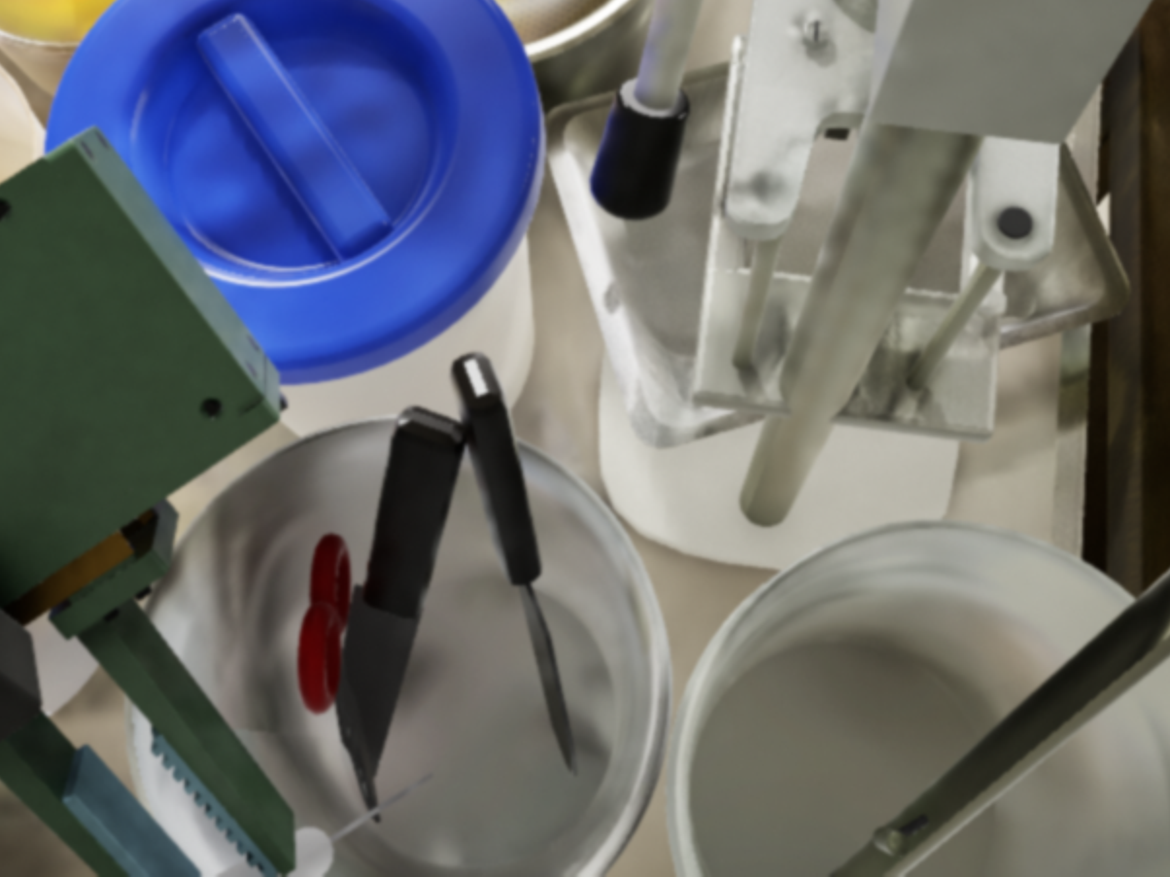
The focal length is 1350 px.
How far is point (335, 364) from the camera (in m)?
0.458
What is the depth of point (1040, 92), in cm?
23.0
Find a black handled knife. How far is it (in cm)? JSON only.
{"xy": [481, 424], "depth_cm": 40.1}
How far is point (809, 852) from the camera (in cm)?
61.9
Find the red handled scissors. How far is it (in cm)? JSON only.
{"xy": [311, 654], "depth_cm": 48.4}
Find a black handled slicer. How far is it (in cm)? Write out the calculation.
Position in the image: (383, 646)
Edges: (363, 583), (425, 599)
Span in the image = sqrt((425 - 363)^2 + (599 - 583)^2) = 64 px
Physical span ≈ 2.4 cm
Distance = focal length * physical span / span in the image = 1350 * 2.4 / 64 = 50.6 cm
